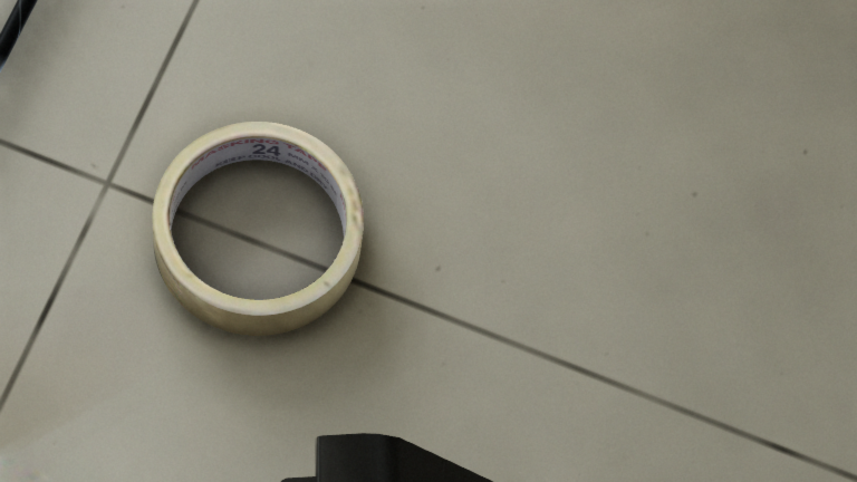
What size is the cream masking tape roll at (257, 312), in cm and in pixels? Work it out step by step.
True span ≈ 9.5 cm
Edges: (257, 121), (257, 335)
Span in the image = 335 - 121 = 214 px
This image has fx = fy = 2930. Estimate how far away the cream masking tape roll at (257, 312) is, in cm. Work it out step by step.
Depth = focal length * true span / span in the image = 2930 * 9.5 / 214 = 130.1 cm
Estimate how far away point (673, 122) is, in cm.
133.0
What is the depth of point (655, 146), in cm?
132.5
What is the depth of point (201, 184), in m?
1.302
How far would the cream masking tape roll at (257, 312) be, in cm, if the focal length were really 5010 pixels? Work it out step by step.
Depth = focal length * true span / span in the image = 5010 * 9.5 / 214 = 222.4 cm
